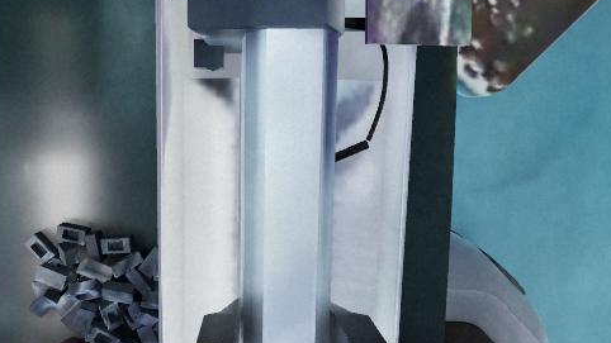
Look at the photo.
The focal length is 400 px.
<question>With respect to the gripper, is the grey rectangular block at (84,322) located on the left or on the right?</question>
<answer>Left!</answer>
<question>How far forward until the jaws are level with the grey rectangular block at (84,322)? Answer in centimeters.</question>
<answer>Around 7.5 cm forward.</answer>
